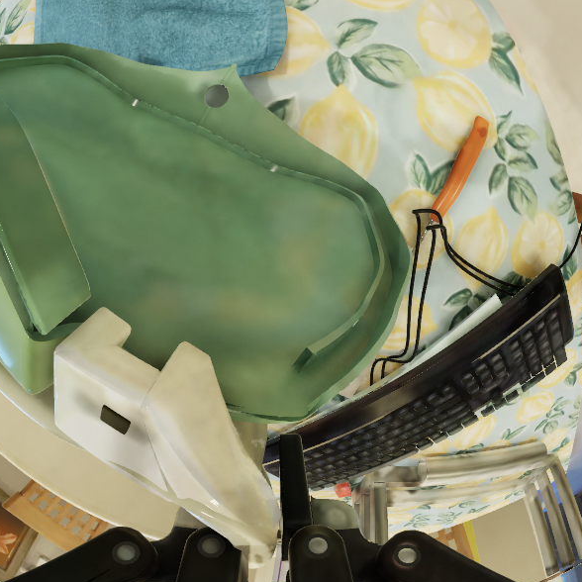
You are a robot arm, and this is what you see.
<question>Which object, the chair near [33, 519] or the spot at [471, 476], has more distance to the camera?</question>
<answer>the chair near [33, 519]</answer>
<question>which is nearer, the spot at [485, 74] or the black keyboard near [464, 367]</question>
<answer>The spot at [485, 74], it seems.</answer>
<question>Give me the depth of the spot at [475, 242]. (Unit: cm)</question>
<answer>27.5 centimetres or so.</answer>
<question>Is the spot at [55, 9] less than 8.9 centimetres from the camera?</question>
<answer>No.</answer>
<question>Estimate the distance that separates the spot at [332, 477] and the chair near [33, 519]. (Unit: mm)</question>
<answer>Looks like 1090 millimetres.</answer>
